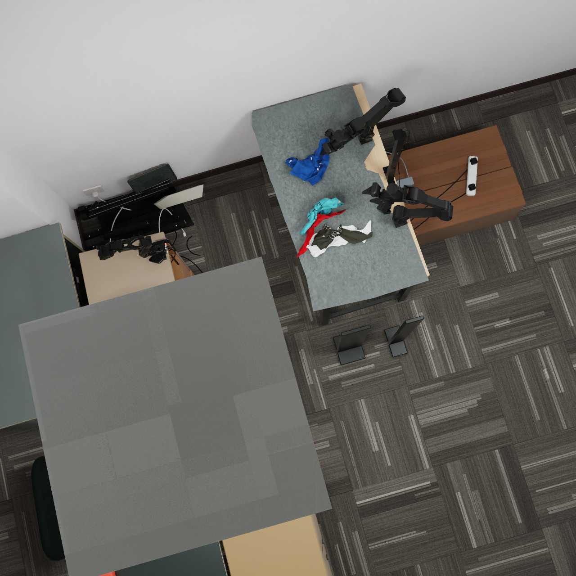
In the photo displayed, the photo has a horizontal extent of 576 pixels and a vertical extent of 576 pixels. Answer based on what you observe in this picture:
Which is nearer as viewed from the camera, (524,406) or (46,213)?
(46,213)

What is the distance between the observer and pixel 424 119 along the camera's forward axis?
4.702 metres

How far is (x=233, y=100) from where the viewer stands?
12.456ft

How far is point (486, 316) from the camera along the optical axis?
4.426m

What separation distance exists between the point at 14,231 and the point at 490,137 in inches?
110.99

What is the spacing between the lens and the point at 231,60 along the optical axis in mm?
3404

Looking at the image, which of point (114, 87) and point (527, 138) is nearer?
point (114, 87)

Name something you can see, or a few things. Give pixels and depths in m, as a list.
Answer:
- dark olive green shirt (323,241): 3.732 m
- turquoise shirt (324,204): 3.651 m
- black panel (353,341): 4.025 m
- blue shirt (312,171): 3.825 m
- red shirt (303,248): 3.695 m

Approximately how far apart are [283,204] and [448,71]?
131.8 centimetres

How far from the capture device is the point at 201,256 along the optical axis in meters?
4.573

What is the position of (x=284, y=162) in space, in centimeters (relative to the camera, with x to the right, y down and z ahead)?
(-2.1, -68.0, 386.8)

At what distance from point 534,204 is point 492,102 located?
74.1 cm

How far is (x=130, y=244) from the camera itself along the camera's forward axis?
331.2 cm

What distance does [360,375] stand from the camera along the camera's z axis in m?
4.383

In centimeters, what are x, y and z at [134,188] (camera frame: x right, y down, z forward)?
(-93.8, -61.0, 436.7)

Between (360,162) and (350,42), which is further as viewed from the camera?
(360,162)

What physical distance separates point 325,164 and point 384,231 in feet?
1.555

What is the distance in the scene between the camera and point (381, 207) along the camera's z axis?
11.145 ft
